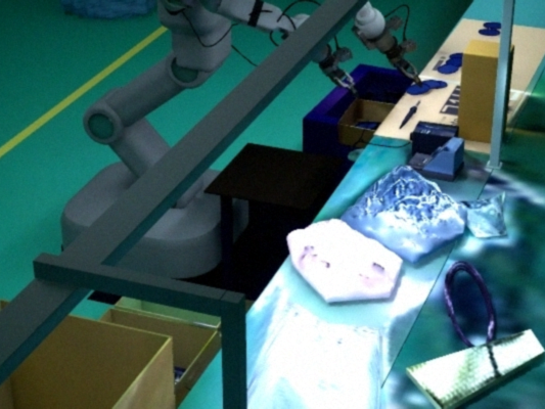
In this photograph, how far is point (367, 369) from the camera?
2774mm

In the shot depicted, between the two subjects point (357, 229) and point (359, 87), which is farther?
point (359, 87)

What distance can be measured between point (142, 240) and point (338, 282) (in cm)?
142.0

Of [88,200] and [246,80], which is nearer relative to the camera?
[246,80]

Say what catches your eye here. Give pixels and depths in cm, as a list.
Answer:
- pale yellow block (452, 387): 274.1 cm
- pinkish white slab (328, 259): 313.7 cm
- dark brown square slab (263, 165): 437.3 cm
- blue-grey stand (435, 168): 363.8 cm

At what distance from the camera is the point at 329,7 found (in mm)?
2900

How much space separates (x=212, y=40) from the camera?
13.520ft

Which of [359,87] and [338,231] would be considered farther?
[359,87]

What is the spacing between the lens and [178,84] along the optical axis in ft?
13.857

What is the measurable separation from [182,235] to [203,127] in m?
2.028

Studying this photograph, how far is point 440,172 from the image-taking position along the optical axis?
143.18 inches

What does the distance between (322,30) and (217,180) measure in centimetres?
156.0

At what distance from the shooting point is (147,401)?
309.6cm

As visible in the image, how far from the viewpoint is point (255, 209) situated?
14.990 ft

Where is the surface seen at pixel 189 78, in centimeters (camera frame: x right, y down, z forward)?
(-27.7, -42.2, 419.3)

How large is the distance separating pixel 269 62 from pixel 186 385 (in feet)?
4.337

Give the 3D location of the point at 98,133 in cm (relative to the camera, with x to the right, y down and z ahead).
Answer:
(-61.3, -25.1, 442.1)

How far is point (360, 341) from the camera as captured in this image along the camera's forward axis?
287.2cm
